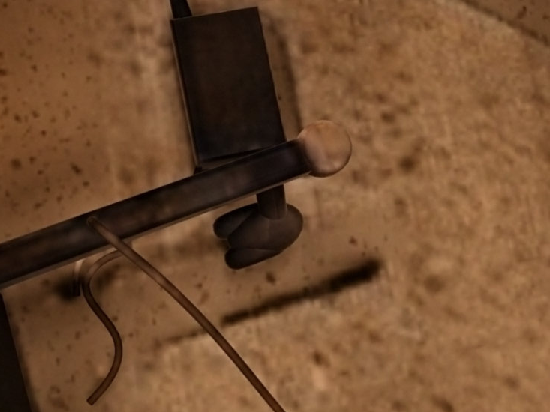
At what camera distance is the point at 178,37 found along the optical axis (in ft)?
1.358

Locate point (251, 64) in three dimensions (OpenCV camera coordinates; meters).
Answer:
(-0.018, -0.109, 0.420)

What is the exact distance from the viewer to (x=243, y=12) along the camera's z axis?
0.424 meters

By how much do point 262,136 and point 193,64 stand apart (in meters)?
0.076

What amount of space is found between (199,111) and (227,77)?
35mm

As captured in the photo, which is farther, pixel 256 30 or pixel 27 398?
pixel 256 30

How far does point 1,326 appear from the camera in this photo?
34.9 centimetres

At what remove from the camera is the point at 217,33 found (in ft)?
1.374

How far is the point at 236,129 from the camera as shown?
41.2cm

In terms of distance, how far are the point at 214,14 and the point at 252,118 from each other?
0.087 m

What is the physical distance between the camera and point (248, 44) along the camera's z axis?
0.421 m

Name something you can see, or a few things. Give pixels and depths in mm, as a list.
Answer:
- black power adapter [234, 125]: 412 mm

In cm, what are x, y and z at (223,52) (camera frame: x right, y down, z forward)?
(-3.9, -11.8, 41.8)

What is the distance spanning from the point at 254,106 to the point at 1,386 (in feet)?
0.837

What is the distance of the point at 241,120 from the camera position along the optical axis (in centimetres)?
41.3

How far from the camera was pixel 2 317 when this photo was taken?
0.355m

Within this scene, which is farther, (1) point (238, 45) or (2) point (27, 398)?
(1) point (238, 45)
